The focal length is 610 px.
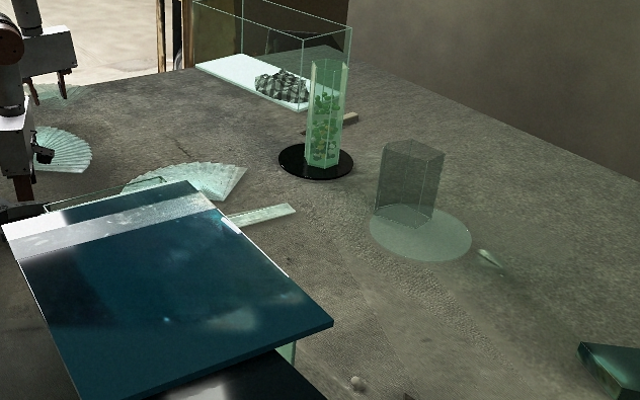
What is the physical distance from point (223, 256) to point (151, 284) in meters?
0.095

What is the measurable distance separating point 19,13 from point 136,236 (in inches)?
29.65

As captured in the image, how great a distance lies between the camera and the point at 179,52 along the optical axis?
9.145ft

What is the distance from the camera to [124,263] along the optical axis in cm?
71.7

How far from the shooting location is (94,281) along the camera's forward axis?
687mm

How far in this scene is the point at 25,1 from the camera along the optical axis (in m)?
1.238

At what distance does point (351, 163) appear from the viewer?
140.6cm

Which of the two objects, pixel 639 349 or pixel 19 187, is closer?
pixel 639 349

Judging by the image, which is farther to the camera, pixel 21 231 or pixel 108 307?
pixel 21 231

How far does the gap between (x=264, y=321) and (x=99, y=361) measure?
0.170m

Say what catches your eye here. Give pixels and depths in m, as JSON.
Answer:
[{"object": "black round disc", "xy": [292, 157], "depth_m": 1.407}, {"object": "glass vase", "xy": [322, 88], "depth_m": 1.279}, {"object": "dark teal panel", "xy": [149, 331], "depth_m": 0.626}, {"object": "glass strips", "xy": [246, 221], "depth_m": 1.162}]

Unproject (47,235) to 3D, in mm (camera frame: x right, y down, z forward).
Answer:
(-339, 44, 752)

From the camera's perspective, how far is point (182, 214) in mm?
818

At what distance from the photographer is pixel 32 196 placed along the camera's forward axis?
1078 millimetres

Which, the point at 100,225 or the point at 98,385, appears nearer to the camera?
the point at 98,385

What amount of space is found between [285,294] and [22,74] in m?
0.935

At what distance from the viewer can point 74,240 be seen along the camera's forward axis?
0.748 meters

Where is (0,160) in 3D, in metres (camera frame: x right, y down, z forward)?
(-0.522, -0.065, 0.988)
